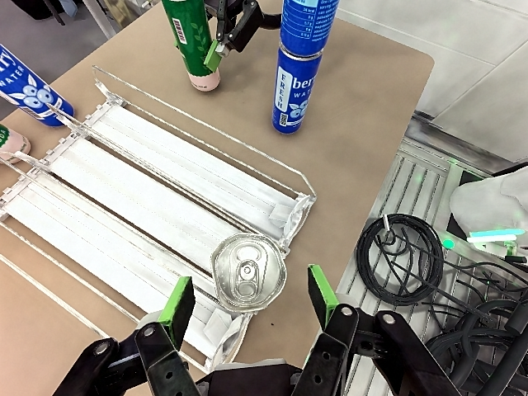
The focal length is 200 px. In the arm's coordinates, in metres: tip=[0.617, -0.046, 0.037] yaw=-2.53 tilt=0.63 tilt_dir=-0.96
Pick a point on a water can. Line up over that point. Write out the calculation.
Water can: at (302, 74)
Spot straight below the gripper: (253, 269)
Offset right in the picture ≈ 0.072 m
Offset up in the picture ≈ 0.210 m
Picture right, in the arm's axes = (cos(yaw), sin(yaw)) = (cos(-2.53), sin(-2.53)) = (-0.819, -0.574)
Picture up, in the arm's axes = (-sin(yaw), cos(yaw)) = (0.574, -0.819)
Move = offset right × picture right + offset up × picture up = 0.072 × (-0.819, -0.574) + 0.210 × (0.574, -0.819) = (0.062, -0.213) m
Goal = tip + move = (0.617, -0.046) + (0.062, -0.213) = (0.679, -0.259) m
Distance to move = √(0.062² + (-0.213)²) = 0.222 m
Lined up already (within 0.02 m)? 0.222 ≥ 0.02, so no
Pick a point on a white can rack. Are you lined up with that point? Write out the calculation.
White can rack: at (196, 237)
Spot straight below the gripper: (253, 269)
Offset right in the picture ≈ -0.074 m
Offset up in the picture ≈ 0.047 m
Picture right, in the arm's axes = (cos(yaw), sin(yaw)) = (cos(-2.53), sin(-2.53)) = (-0.819, -0.574)
Picture up, in the arm's axes = (-sin(yaw), cos(yaw)) = (0.574, -0.819)
Move = offset right × picture right + offset up × picture up = -0.074 × (-0.819, -0.574) + 0.047 × (0.574, -0.819) = (0.088, 0.004) m
Goal = tip + move = (0.617, -0.046) + (0.088, 0.004) = (0.705, -0.042) m
Distance to move = √(0.088² + 0.004²) = 0.088 m
Lined up (within 0.02 m)? 0.088 ≥ 0.02, so no
